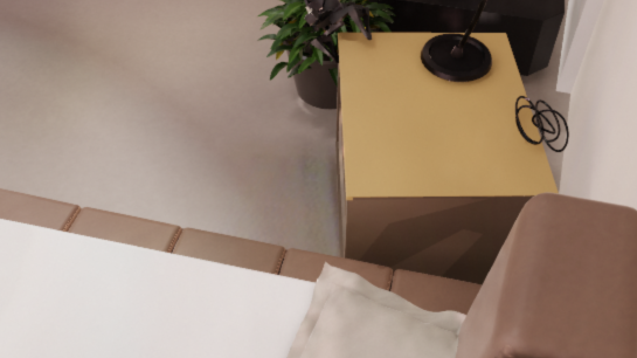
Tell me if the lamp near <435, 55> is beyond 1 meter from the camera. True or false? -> True.
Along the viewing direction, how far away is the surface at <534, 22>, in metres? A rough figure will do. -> The depth is 1.9 meters.
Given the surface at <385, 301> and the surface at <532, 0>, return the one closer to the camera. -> Should be the surface at <385, 301>.
